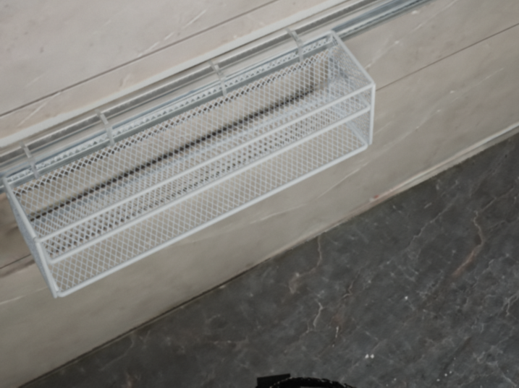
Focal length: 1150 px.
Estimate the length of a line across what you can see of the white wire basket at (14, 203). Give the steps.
True size: about 13.7 cm
Opposite edges: (177, 116), (226, 217)
Size in the image = sqrt((226 - 177)^2 + (217 - 116)^2) = 112 px
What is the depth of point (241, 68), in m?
1.360
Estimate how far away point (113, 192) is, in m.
1.394
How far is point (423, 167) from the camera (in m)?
1.813
